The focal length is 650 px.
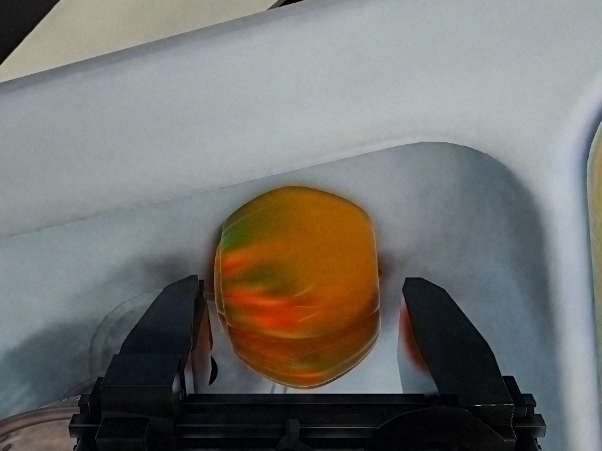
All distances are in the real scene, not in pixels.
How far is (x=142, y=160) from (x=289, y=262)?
61 millimetres

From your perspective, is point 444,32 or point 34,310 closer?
point 444,32

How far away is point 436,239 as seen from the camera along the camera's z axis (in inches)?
7.47

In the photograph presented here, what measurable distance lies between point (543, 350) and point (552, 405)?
1.6 centimetres

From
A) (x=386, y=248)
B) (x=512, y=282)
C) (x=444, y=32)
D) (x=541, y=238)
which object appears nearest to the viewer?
(x=444, y=32)

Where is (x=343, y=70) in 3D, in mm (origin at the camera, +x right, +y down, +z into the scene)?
(7, -26, 111)

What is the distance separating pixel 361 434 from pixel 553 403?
52mm

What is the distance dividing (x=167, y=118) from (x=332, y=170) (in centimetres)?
7.6

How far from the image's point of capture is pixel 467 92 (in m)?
0.113

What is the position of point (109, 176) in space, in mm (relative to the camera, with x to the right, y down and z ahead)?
(-35, -9, 120)

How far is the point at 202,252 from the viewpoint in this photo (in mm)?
196

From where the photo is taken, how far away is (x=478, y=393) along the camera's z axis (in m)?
0.135

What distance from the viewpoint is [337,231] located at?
175 mm

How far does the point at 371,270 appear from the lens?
178 mm

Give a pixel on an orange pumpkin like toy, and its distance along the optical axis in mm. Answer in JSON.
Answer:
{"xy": [302, 315], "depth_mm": 170}

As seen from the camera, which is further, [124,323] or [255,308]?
[124,323]

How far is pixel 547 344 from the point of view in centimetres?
15.1

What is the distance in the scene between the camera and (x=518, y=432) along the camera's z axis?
0.139 meters
